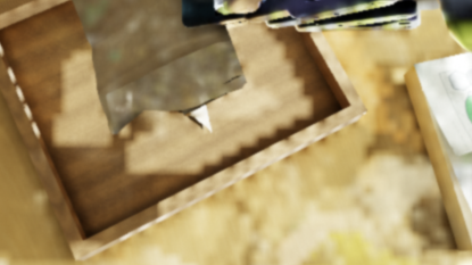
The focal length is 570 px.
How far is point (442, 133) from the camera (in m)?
0.365
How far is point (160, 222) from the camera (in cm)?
36.0
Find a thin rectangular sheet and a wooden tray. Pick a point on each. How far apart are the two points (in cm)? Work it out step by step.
Thin rectangular sheet: at (117, 6), depth ≈ 29.6 cm
Wooden tray: at (350, 115), depth ≈ 36.1 cm
Offset in the image plane ≈ 14.7 cm
Depth offset = 36.1 - 29.6 = 6.5 cm
Distance = √(offset in the image plane² + depth offset²) = √(14.7² + 6.5²) = 16.1 cm
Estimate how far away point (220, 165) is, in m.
0.364
